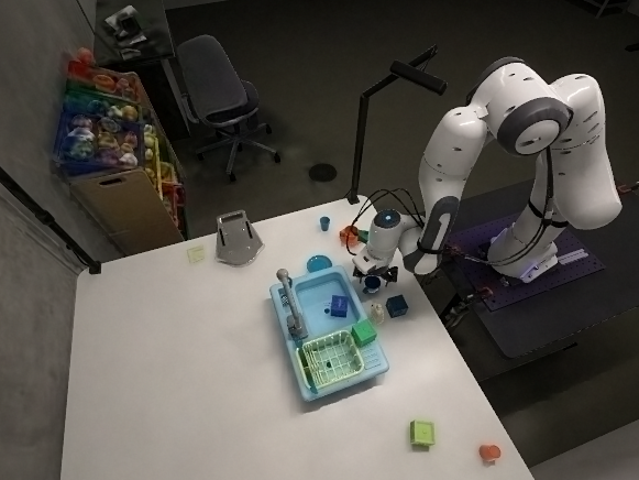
**Question:** Measure the straight-line distance from the pale green dish rack at 339,379 to the grey metal plate at 231,240. [metres]
**Answer:** 0.70m.

**Question:** In this picture, how far from the camera is the spot at pixel 246,279? [metres]
**Answer:** 1.21m.

**Question:** Looking at this photo, what's the depth of the pale green dish rack at 339,379? [metres]
**Answer:** 0.88m.

**Question:** What is the distance between the camera and the grey metal plate at 231,240? [metres]
**Answer:** 1.30m.

